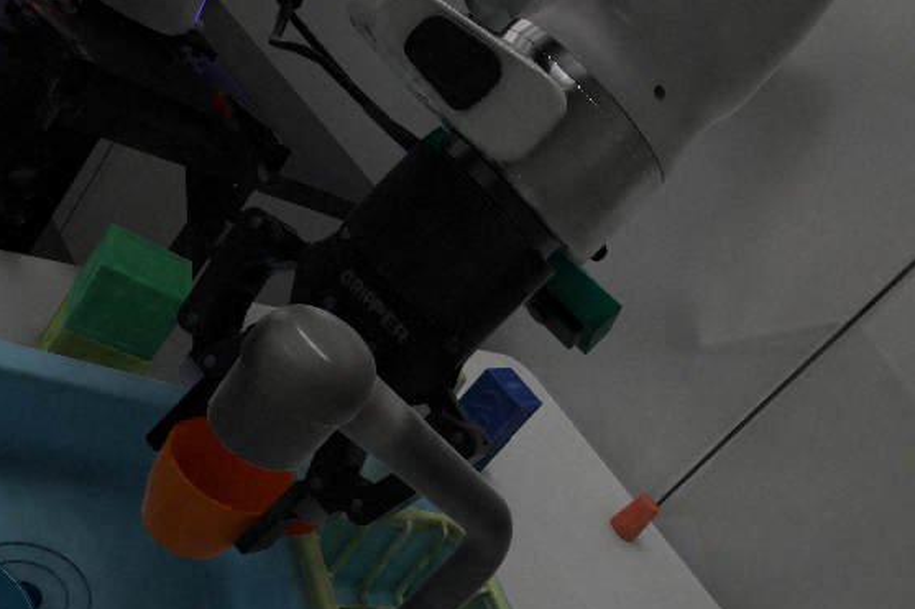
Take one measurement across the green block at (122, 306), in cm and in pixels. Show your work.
Physical span ≈ 7.4 cm
Edges: (104, 344), (154, 243)
Span in pixels = √((154 - 104)² + (344 - 243)²) = 113 px
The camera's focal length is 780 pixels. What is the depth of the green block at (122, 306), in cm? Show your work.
Distance = focal length × physical span / span in pixels = 780 × 7.4 / 113 = 51.1 cm
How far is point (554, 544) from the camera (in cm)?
83.6
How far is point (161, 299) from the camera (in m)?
0.489
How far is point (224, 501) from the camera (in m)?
0.353
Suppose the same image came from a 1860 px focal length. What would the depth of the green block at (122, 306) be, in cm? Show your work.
Distance = focal length × physical span / span in pixels = 1860 × 7.4 / 113 = 121.8 cm
